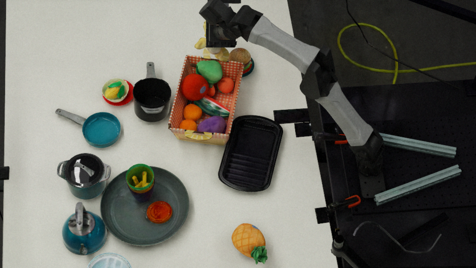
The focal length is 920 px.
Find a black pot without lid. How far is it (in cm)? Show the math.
Location: (148, 104)
Edges: (148, 121), (154, 68)
Size in the image = sqrt((154 - 148)^2 + (121 - 68)^2) = 53 px
Physical size: about 16.9 cm
Depth = focal length * physical size / size in the image = 920 * 16.9 / 53 = 293.4 cm
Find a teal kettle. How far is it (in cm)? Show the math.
Location: (90, 244)
Edges: (69, 250), (97, 214)
Size in the image = sqrt((97 - 69)^2 + (250 - 214)^2) = 46 px
Physical size: about 12.4 cm
Depth = focal length * physical size / size in the image = 920 * 12.4 / 46 = 248.0 cm
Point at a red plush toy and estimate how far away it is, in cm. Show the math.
Location: (195, 90)
Edges: (184, 97), (204, 77)
Size in the image = sqrt((204 - 184)^2 + (97 - 77)^2) = 28 px
Physical size: about 8.1 cm
Depth = focal length * physical size / size in the image = 920 * 8.1 / 28 = 266.1 cm
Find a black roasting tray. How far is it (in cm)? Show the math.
Location: (261, 138)
Edges: (225, 147), (276, 159)
Size in the image = sqrt((276 - 225)^2 + (159 - 147)^2) = 52 px
Physical size: about 15.3 cm
Depth = focal length * physical size / size in the image = 920 * 15.3 / 52 = 270.7 cm
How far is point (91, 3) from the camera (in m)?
3.005
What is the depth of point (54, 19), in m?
2.968
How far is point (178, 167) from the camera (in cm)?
268.9
